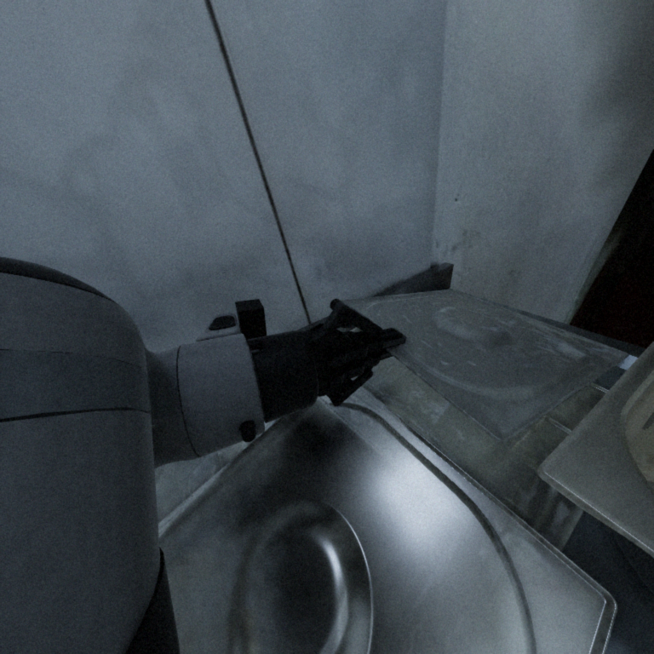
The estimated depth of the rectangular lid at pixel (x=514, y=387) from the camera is 20.1 centimeters.
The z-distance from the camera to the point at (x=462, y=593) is 14.6 centimeters.
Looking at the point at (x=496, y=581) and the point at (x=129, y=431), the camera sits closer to the point at (x=129, y=431).
